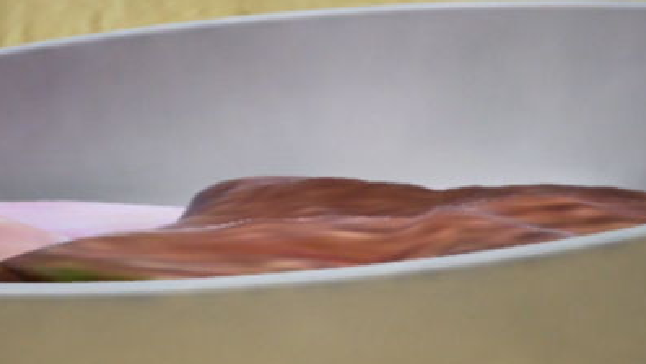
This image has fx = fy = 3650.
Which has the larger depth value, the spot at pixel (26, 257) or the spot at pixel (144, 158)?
spot at pixel (144, 158)
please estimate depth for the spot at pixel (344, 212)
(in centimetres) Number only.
51.7
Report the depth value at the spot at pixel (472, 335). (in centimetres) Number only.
42.6
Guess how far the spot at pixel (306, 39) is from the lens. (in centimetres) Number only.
61.0
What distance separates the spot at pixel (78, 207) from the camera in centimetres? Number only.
58.7
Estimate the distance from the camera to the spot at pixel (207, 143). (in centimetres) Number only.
60.8
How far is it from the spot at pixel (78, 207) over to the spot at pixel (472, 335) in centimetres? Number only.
17.1
